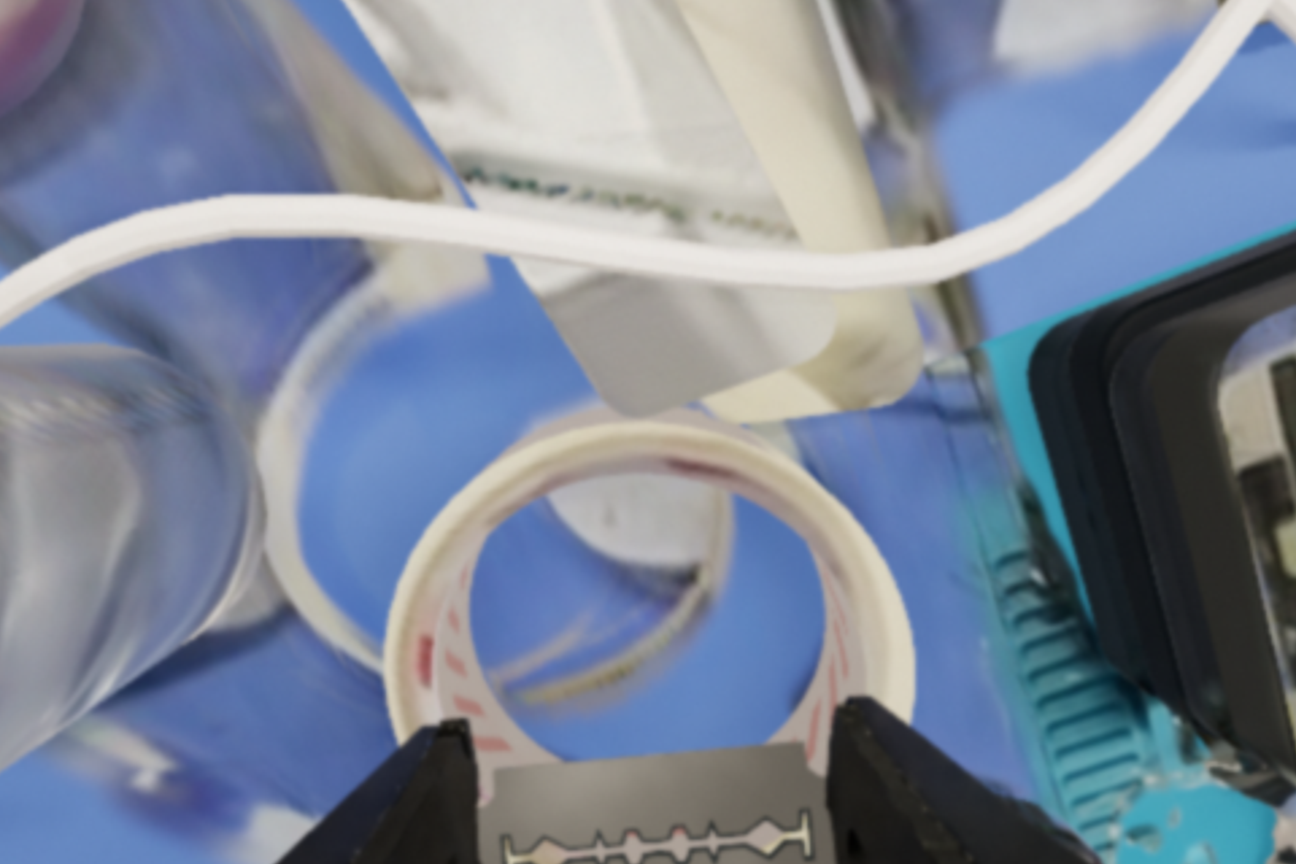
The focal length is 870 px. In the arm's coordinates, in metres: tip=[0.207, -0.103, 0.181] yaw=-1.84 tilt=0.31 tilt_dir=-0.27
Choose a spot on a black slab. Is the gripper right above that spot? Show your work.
Black slab: pixel (1048, 346)
Spot straight below the gripper: (645, 561)
Offset right in the picture ~ 0.075 m
Offset up in the picture ~ 0.038 m
Picture right, in the arm's axes = (cos(yaw), sin(yaw)) = (cos(-1.84), sin(-1.84)) = (-0.266, -0.964)
Picture up, in the arm's axes = (-sin(yaw), cos(yaw)) = (0.964, -0.266)
Move = offset right * picture right + offset up * picture up = 0.075 * (-0.266, -0.964) + 0.038 * (0.964, -0.266) = (0.017, -0.082) m
New position = tip + move = (0.207, -0.103) + (0.017, -0.082) = (0.224, -0.185) m
Distance to move = sqrt(0.017**2 + (-0.082)**2) = 0.084 m
Lined up (within 0.02 m)? 0.084 >= 0.02, so no
